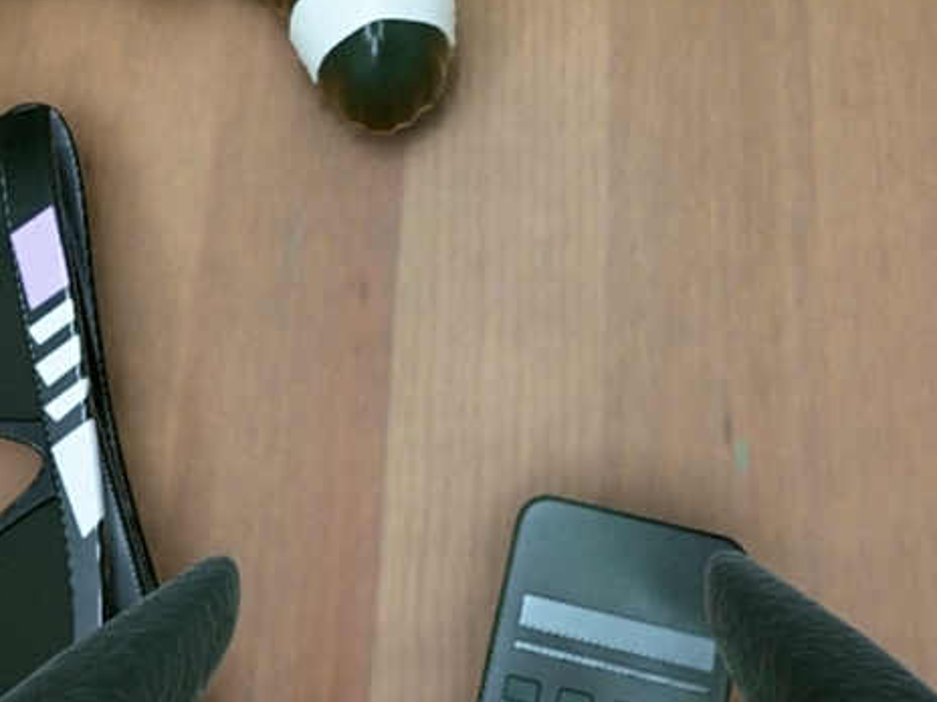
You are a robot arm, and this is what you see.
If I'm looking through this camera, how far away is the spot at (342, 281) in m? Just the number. 0.273
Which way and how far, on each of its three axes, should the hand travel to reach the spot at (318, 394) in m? left by 0.031, up by 0.014, forward by 0.068
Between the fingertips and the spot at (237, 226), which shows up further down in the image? the fingertips
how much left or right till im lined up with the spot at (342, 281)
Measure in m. left by 0.027
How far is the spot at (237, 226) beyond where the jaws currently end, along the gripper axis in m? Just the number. 0.082
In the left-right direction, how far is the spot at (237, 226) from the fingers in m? left by 0.050
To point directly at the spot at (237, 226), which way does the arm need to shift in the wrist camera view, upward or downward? up
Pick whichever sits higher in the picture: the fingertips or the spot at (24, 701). the fingertips
